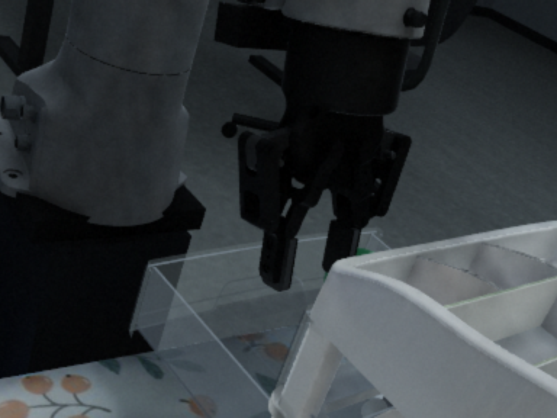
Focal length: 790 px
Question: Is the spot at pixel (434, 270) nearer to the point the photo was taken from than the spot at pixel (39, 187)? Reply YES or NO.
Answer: YES.

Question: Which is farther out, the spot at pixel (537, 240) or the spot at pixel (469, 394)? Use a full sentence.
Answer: From the camera's viewpoint, the farther of the spot at pixel (537, 240) and the spot at pixel (469, 394) is the spot at pixel (537, 240).

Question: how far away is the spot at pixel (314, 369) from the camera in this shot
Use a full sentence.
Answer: The spot at pixel (314, 369) appears at a camera distance of 36.9 cm.

